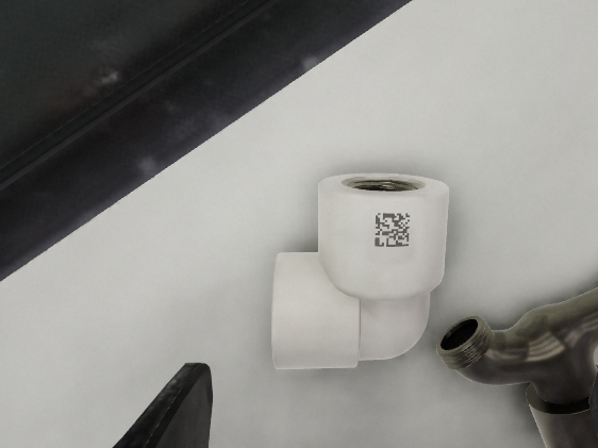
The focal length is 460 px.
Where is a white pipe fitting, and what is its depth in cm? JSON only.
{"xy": [364, 277], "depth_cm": 11.8}
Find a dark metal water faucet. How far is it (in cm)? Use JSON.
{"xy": [550, 350], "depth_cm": 14.5}
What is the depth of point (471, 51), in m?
0.150
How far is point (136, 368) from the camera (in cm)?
15.0
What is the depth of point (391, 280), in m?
0.118
